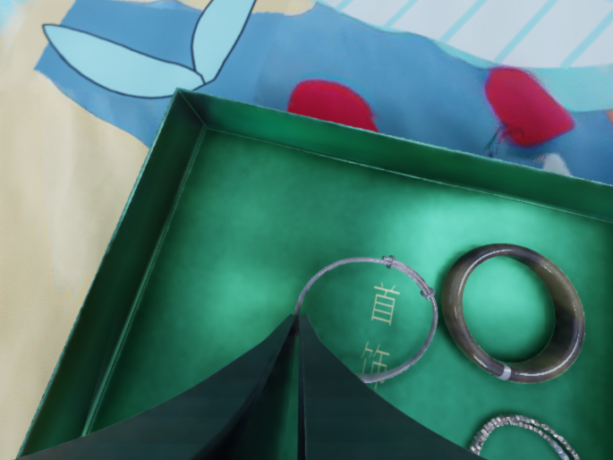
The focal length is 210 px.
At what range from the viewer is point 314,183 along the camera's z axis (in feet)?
0.464

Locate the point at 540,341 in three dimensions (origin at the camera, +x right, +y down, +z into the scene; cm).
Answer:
(13.9, 6.5, 12.4)

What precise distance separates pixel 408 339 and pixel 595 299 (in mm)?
118

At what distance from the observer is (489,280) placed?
0.130 meters

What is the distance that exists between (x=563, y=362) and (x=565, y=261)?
6.0cm

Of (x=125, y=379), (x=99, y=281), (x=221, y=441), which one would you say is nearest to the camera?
(x=221, y=441)

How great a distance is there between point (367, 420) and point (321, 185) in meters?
0.126

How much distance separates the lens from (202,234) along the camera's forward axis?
138mm

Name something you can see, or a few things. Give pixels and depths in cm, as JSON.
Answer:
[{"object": "thin silver bangle", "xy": [412, 274], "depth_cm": 9.7}, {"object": "silver beaded jewellery", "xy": [521, 419], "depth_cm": 11.6}, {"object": "dark brown bangle", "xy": [517, 372], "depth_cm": 11.1}]

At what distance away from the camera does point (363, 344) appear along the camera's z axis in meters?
0.126

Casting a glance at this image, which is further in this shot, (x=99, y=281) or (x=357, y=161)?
(x=357, y=161)

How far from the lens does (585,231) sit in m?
0.133

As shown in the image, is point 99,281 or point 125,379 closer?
point 99,281

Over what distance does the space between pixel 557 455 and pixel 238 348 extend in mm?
184

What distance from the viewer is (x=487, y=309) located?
0.417 feet

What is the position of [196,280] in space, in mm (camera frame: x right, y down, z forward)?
(-68, 31, 133)

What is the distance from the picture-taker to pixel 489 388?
0.396 ft

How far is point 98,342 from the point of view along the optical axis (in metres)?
0.113
